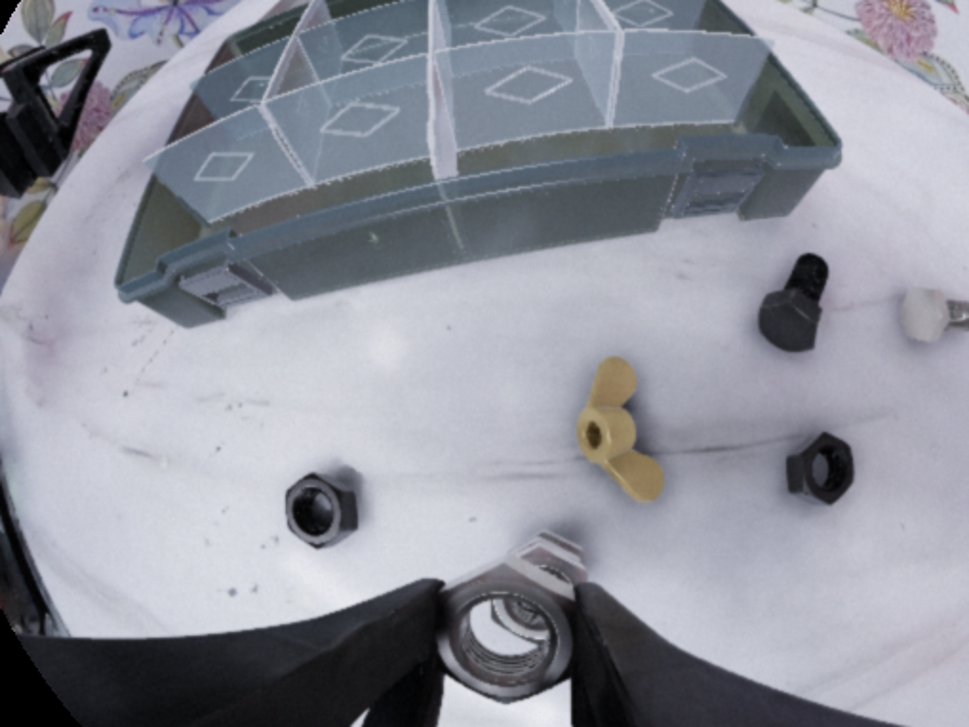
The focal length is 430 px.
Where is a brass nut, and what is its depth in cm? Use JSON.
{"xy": [602, 431], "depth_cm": 12.2}
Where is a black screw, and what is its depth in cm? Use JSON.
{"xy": [808, 278], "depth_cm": 14.2}
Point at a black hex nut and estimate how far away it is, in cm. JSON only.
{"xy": [802, 476], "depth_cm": 12.0}
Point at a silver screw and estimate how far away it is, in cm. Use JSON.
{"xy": [916, 311], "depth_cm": 14.2}
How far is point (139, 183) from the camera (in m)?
0.200
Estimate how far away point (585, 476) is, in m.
0.134
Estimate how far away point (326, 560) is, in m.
0.121
